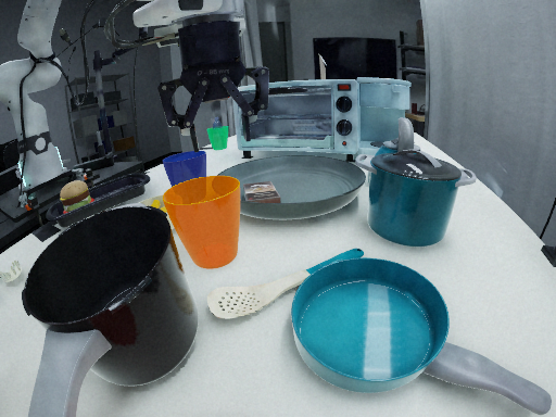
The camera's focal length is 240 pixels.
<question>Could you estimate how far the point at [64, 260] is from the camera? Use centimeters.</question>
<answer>13.9 cm</answer>
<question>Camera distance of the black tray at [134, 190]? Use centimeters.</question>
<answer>44.7 cm</answer>
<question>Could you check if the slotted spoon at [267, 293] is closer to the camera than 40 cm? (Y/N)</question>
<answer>Y</answer>
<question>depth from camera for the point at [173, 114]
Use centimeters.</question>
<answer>27.1 cm</answer>
